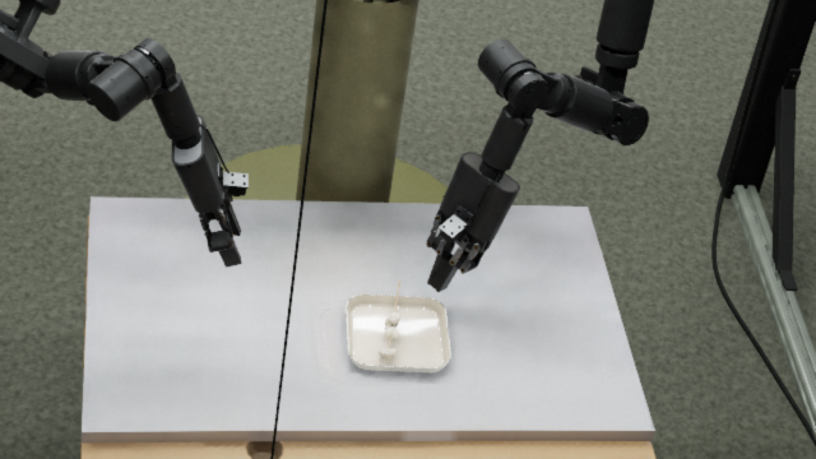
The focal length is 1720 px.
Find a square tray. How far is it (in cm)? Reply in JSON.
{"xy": [413, 352], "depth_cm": 251.5}
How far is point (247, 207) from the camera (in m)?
2.725
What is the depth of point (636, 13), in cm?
254.9
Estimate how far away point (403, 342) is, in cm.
252.8
